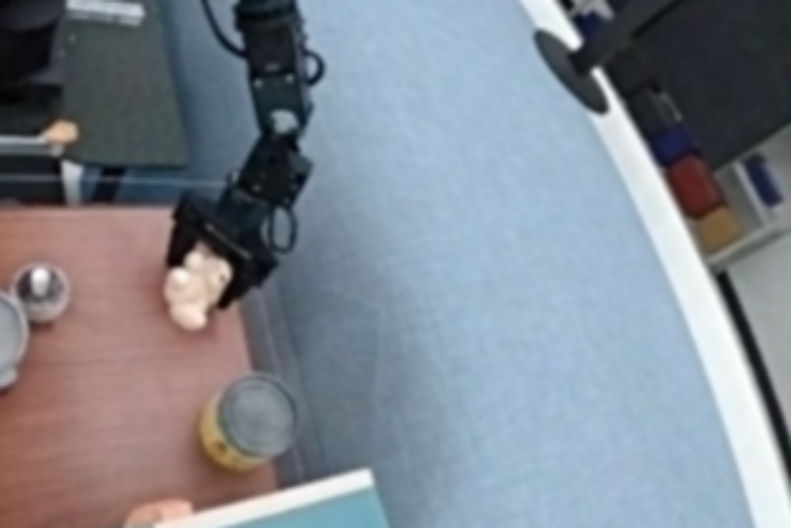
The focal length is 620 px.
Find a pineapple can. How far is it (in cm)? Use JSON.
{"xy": [262, 407], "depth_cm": 46.7}
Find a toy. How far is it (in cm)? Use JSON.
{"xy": [183, 300], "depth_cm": 49.7}
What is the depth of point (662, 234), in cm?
92.6
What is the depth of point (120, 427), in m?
0.452
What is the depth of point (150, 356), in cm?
48.8
